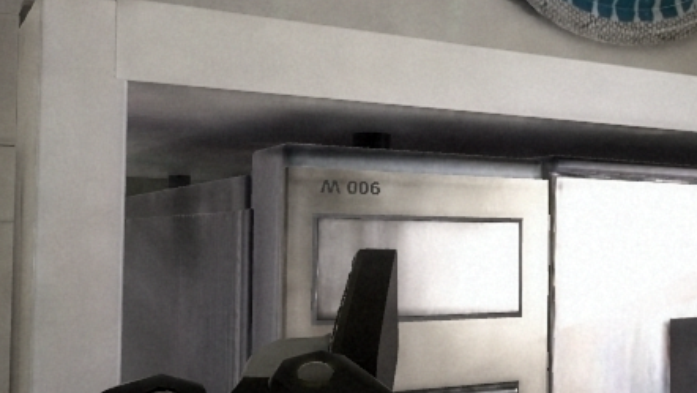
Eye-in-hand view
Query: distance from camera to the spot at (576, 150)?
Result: Approx. 35.3cm
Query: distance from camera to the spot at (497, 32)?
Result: Approx. 70.7cm
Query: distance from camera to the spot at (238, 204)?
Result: Approx. 26.7cm
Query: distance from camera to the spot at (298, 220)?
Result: Approx. 23.5cm
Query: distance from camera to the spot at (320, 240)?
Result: Approx. 23.7cm
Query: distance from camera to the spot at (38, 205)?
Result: Approx. 19.7cm
